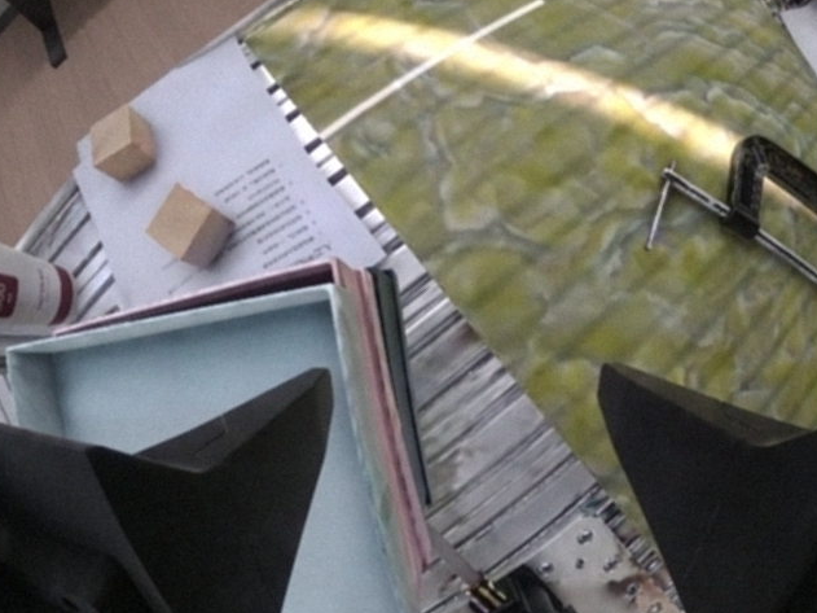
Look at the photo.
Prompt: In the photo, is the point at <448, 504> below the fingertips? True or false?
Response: True.

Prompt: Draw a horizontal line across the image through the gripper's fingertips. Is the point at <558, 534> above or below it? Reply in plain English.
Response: The point at <558, 534> appears below the gripper's fingertips in the image.

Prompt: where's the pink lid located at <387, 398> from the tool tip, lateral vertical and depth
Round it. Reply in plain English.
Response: I can touch the pink lid located at <387, 398> with my fingertips by moving 3 centimetres to the left, 5 centimetres down and 9 centimetres forward.

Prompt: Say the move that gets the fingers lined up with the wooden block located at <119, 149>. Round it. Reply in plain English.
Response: In the plane at right angles to the fingers, the tool must move to align with the wooden block located at <119, 149> by 29 centimetres to the left and 8 centimetres up.

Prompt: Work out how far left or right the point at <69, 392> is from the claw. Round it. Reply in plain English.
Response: The TCP must translate sideways to align with the point at <69, 392>, by 17 centimetres to the left.

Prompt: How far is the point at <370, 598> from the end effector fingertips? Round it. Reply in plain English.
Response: Distance from the claw tips to the point at <370, 598> is estimated at 11 centimetres.

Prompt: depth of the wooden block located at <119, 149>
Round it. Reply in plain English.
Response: In camera coordinates, the wooden block located at <119, 149> has a depth of 31 centimetres.

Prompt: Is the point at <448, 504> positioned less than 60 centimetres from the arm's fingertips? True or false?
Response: True.

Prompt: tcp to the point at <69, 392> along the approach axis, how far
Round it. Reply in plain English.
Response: The forward offset of the point at <69, 392> from the gripper's fingertips along the gripper's pointing direction is 4 centimetres.

